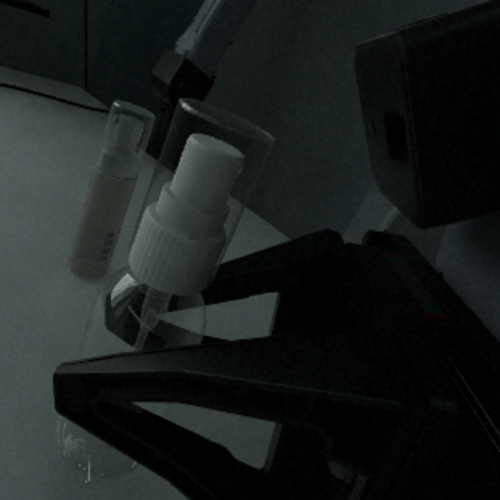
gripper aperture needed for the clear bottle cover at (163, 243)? Around 2.2 centimetres, I'd say.
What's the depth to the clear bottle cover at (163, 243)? Roughly 8.7 centimetres from the viewpoint.
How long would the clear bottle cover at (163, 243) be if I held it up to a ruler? It comes to about 4.3 centimetres.
